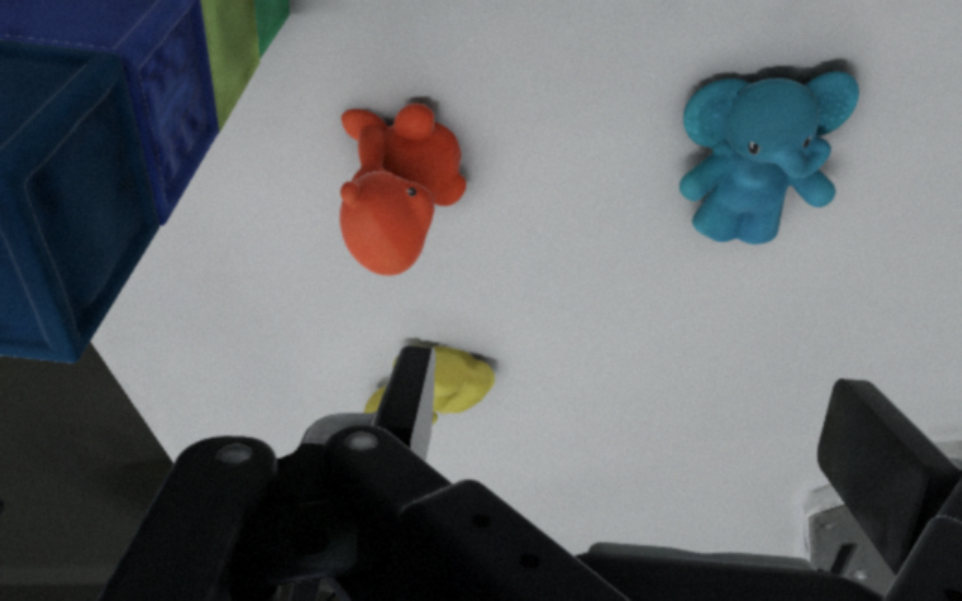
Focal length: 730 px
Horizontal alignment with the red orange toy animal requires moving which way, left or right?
Left.
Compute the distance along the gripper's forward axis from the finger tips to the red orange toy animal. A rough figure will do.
16 centimetres.
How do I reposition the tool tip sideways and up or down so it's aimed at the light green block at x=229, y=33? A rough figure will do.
12 centimetres left / 7 centimetres up.
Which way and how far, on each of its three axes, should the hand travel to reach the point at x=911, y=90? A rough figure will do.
16 centimetres right / 5 centimetres up / 21 centimetres forward.
